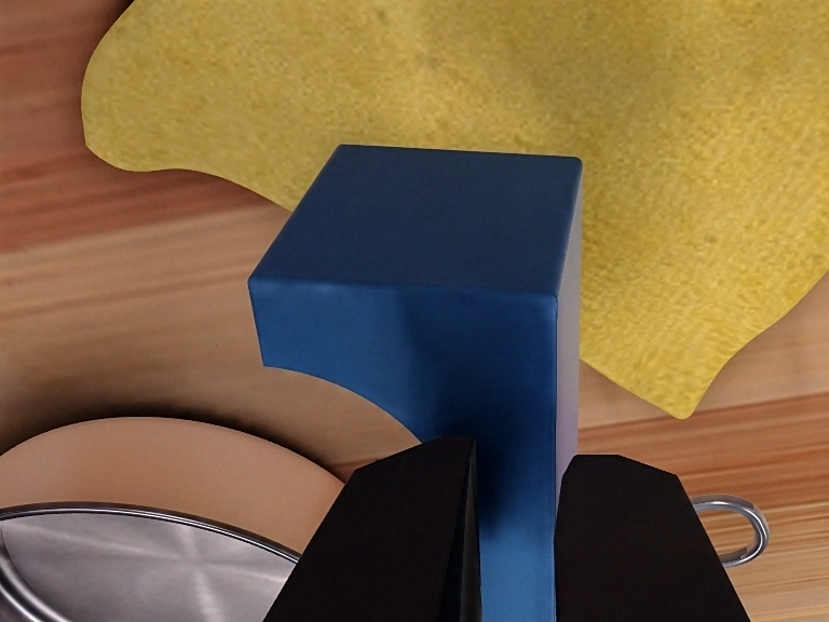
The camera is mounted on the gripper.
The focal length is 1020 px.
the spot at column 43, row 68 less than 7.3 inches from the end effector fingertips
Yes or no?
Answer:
Yes
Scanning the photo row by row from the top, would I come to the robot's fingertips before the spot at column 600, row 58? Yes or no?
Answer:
No
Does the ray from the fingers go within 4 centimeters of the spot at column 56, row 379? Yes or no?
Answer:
No
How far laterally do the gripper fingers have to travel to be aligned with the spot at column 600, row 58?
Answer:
10 millimeters to the right
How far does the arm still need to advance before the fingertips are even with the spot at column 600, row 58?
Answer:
60 millimeters
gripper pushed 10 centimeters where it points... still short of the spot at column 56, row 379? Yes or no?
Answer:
No
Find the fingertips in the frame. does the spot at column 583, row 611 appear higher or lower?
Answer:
Lower
